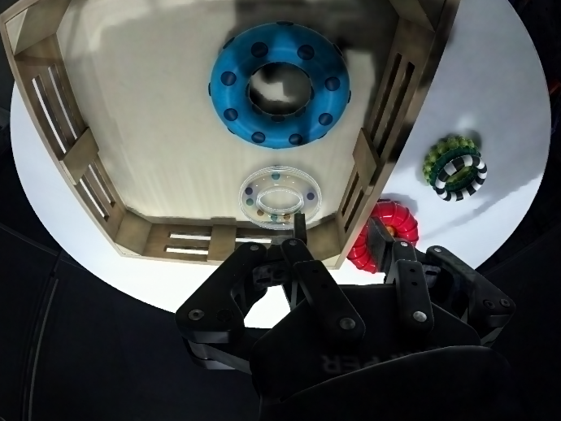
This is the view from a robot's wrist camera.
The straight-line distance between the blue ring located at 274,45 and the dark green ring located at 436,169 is 18.1 cm.
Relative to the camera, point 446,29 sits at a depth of 8.6 cm.
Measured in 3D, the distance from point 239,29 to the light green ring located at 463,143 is 21.4 cm.
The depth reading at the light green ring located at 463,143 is 18.8 cm.
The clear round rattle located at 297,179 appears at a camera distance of 22.3 cm.
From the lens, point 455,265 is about 9.9 cm away.
